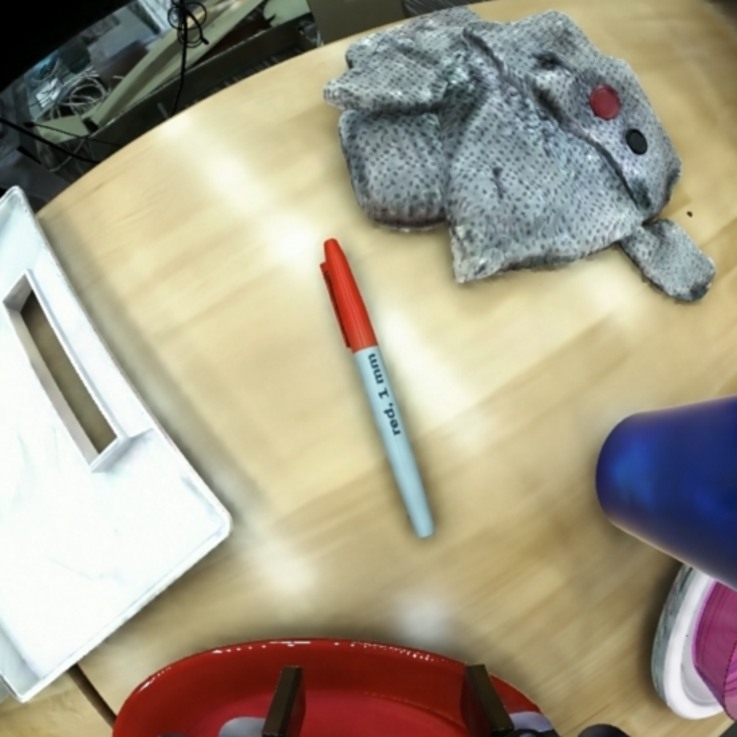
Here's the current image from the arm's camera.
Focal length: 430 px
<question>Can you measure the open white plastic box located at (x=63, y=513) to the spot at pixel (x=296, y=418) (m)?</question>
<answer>0.14 meters</answer>
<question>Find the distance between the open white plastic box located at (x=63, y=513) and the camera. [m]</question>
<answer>It's about 0.18 meters away.</answer>
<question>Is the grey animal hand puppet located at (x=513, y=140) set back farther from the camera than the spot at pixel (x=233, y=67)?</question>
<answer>No</answer>
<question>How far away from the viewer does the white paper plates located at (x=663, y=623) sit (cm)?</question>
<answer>Approximately 17 centimeters.</answer>
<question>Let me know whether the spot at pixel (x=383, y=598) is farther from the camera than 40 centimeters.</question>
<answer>No</answer>
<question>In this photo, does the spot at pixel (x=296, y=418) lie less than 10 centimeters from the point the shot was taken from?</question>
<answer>No</answer>
